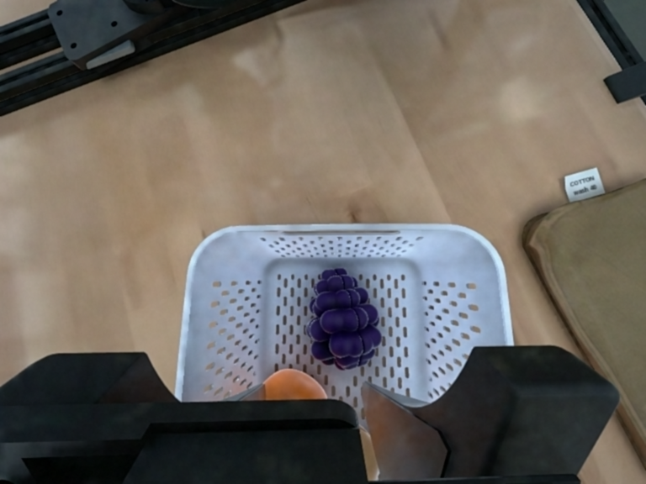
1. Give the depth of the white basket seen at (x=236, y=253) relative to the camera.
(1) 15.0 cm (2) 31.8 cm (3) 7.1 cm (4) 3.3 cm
1
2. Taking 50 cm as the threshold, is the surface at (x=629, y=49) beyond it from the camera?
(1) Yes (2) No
2
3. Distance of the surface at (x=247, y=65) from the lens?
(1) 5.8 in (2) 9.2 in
2
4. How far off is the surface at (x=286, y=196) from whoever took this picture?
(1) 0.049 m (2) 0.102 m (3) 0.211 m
3
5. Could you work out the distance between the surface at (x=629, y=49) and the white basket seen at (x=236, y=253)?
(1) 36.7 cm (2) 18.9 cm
1
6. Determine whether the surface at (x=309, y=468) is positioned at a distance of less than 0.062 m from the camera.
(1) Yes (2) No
1
